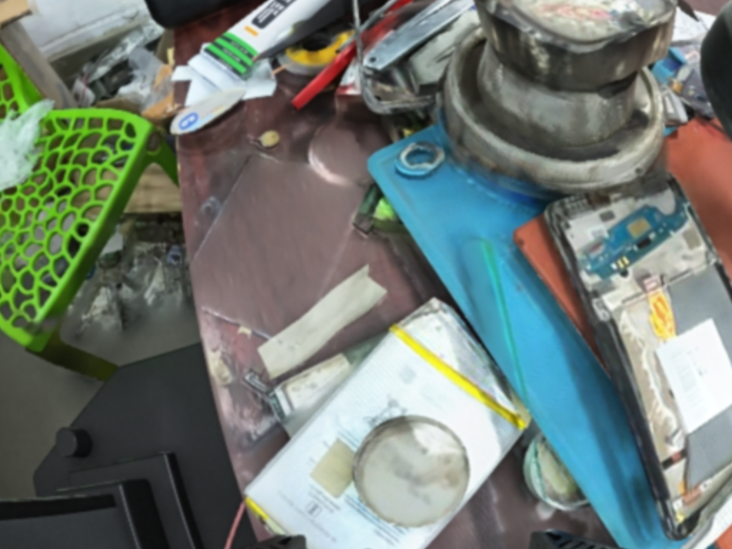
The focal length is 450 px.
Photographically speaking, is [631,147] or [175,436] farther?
[175,436]

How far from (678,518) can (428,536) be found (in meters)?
0.093

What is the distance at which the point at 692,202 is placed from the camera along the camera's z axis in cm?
16.3

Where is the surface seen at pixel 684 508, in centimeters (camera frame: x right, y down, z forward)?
(11.0, 8.8, 11.8)

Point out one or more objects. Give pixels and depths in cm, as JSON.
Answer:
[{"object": "round metal stand", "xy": [508, 136], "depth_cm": 17.4}, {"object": "silver round container", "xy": [405, 452], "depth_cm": 14.3}, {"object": "green plastic chair", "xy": [140, 156], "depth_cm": 67.1}, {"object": "opened phone", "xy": [691, 369], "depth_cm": 13.5}]

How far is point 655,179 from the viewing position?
16.4cm

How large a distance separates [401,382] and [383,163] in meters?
0.096

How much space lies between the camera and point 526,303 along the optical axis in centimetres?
16.9

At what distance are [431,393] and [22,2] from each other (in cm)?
124.5

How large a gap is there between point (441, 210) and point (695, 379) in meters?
0.126

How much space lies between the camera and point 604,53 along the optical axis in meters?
0.124

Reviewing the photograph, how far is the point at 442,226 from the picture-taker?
18.5cm

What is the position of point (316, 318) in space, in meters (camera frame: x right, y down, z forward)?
(-0.021, 0.019, 0.195)

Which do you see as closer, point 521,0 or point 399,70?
point 521,0

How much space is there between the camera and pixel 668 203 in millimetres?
159

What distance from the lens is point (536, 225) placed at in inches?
6.54

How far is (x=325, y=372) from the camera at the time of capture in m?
0.179

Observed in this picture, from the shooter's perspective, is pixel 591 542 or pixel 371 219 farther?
pixel 371 219
